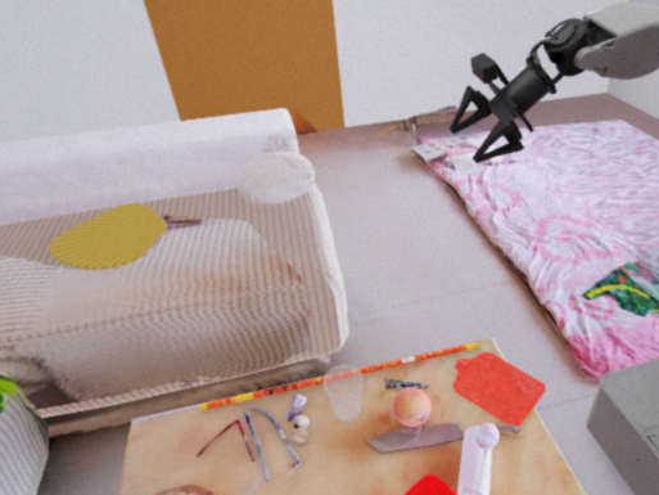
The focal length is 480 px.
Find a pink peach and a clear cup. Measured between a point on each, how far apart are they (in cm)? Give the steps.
Pink peach: at (411, 401), depth ≈ 90.8 cm
Clear cup: at (348, 385), depth ≈ 97.8 cm
Offset in the image plane ≈ 12.6 cm
Depth offset = 97.8 − 90.8 = 7.0 cm
Distance = √(offset in the image plane² + depth offset²) = √(12.6² + 7.0²) = 14.4 cm
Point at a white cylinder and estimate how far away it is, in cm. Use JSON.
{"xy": [477, 469], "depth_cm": 81.4}
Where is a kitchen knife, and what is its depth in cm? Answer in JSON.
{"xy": [418, 433], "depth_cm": 92.1}
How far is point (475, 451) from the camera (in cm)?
84.0
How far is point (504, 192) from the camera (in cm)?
254.3
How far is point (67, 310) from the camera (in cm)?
130.1
